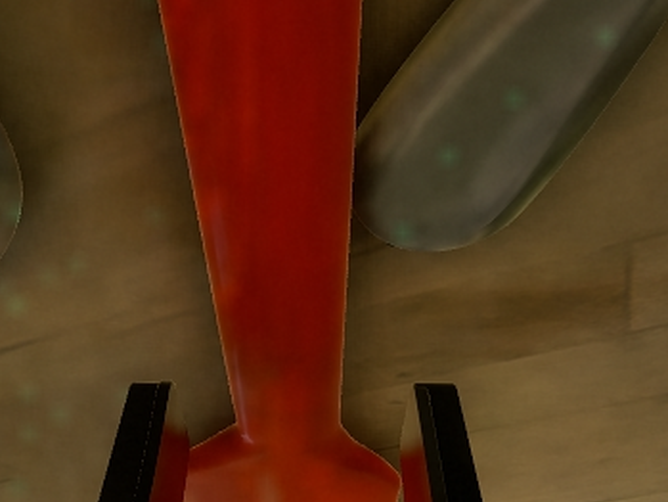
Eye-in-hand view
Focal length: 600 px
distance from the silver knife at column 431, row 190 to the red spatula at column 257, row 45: 31 millimeters
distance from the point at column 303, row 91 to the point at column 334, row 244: 23 millimeters
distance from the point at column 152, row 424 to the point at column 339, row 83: 55 millimeters
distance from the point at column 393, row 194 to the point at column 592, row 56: 27 millimeters
